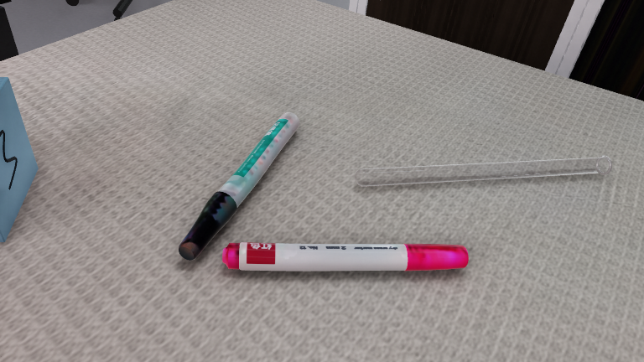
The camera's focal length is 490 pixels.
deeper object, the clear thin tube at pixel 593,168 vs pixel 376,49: pixel 376,49
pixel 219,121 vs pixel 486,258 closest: pixel 486,258
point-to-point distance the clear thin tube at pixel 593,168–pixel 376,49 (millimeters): 257
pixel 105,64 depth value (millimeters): 459
